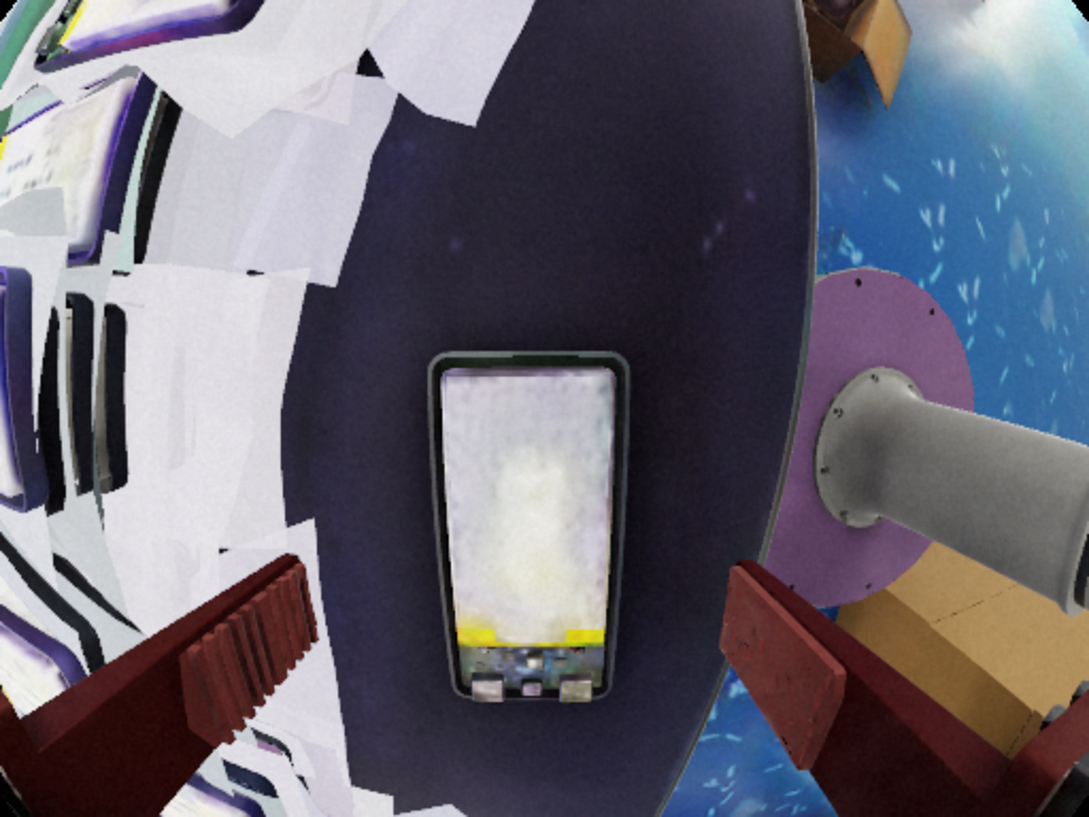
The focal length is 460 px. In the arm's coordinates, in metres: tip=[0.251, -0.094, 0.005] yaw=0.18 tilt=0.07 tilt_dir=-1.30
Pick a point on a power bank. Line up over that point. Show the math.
Power bank: pixel (537, 413)
Going straight down, the gripper lands at: (522, 520)
Gap right in the image ≈ 0.004 m
Gap up in the image ≈ 0.036 m
Image right, in the arm's axes = (cos(yaw), sin(yaw)) = (cos(0.18), sin(0.18)) = (0.984, 0.179)
Image up, in the arm's axes = (-sin(yaw), cos(yaw)) = (-0.179, 0.984)
Move = gap right × image right + gap up × image up = 0.004 × (0.984, 0.179) + 0.036 × (-0.179, 0.984) = (-0.003, 0.036) m
Goal = tip + move = (0.251, -0.094) + (-0.003, 0.036) = (0.248, -0.058) m
Length of the move = √((-0.003)² + 0.036²) = 0.036 m
Already lined up (within 0.02 m)? 0.036 ≥ 0.02, so no
